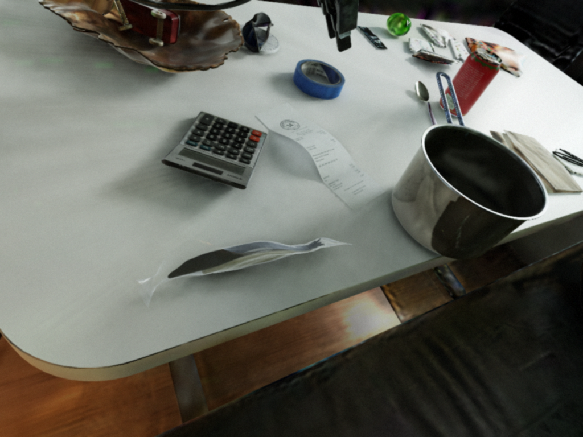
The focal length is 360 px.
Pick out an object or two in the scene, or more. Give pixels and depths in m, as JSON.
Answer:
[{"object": "calculator", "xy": [214, 158], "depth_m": 0.457}, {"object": "blue tape", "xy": [335, 79], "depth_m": 0.691}, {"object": "white receipt", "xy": [339, 163], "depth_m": 0.539}, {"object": "red can", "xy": [476, 66], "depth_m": 0.683}, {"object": "steel pot", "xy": [499, 193], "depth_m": 0.521}]

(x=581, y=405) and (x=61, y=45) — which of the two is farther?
(x=581, y=405)

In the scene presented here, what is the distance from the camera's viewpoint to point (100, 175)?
16.24 inches

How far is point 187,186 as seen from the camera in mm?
438

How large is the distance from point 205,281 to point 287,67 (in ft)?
1.626

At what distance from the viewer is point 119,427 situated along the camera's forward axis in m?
0.858

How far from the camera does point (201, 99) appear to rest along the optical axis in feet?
1.828

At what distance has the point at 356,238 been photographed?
0.459 m

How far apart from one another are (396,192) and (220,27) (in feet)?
1.382

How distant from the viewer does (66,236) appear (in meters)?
0.354

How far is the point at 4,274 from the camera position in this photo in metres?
0.316

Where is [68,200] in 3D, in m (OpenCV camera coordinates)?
(-0.236, -0.019, 0.380)

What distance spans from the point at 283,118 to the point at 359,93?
0.215 m

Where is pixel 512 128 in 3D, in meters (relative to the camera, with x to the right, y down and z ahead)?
(0.497, -0.203, 0.805)

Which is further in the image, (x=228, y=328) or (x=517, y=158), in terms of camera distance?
(x=517, y=158)

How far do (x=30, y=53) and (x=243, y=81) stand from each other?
0.311m

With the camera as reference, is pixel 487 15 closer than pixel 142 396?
No

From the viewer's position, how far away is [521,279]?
2.671 feet
